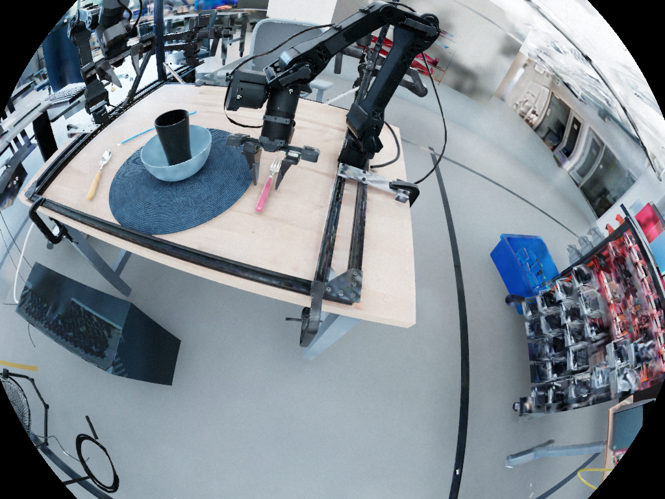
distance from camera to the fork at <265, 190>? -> Close to 48.4 centimeters.
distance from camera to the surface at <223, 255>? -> Close to 40.0 centimeters.
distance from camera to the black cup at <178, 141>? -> Close to 40.0 centimeters.
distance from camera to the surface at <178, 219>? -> Close to 41.0 centimeters.
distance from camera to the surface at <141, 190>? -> Close to 42.2 centimeters.
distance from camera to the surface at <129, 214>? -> Close to 38.4 centimeters.
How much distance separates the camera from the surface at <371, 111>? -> Looks like 45.3 centimeters.
